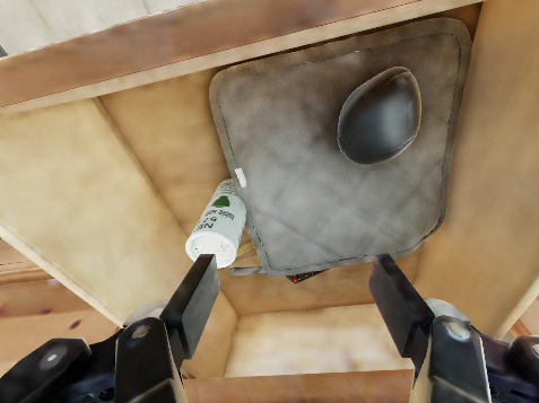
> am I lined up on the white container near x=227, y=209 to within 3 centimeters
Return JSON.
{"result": false}
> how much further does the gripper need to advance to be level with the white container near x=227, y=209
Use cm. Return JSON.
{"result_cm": 8.8}
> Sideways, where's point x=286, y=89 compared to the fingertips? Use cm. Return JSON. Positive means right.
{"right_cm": -0.5}
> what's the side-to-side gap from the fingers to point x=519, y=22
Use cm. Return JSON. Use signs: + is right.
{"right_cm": 14.1}
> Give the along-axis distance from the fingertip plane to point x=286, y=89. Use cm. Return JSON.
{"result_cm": 11.5}
